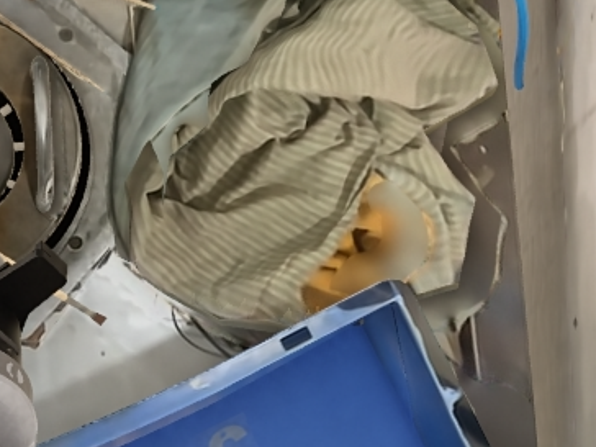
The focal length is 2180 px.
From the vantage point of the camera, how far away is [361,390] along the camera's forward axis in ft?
5.549

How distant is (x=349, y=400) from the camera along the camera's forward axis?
5.543ft

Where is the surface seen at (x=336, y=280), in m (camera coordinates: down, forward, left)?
(0.043, 1.656, -0.029)

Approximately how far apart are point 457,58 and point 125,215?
288 mm

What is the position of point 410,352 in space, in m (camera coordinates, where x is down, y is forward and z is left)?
(0.094, 1.598, -0.082)

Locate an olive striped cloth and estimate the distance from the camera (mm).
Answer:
(328, 138), 1689 mm

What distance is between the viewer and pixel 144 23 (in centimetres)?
173.4

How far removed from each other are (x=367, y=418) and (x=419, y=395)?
2.90 inches

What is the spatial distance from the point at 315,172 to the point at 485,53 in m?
0.167

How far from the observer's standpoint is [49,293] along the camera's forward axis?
4.163 ft

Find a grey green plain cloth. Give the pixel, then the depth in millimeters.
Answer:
[200, 36], 1715 millimeters

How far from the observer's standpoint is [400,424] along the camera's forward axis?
1688 mm

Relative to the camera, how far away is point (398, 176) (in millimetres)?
1686

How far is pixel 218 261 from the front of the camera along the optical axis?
1683 millimetres

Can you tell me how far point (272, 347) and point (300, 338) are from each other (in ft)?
0.070

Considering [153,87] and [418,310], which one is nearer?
[418,310]

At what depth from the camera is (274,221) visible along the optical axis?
168.3 centimetres
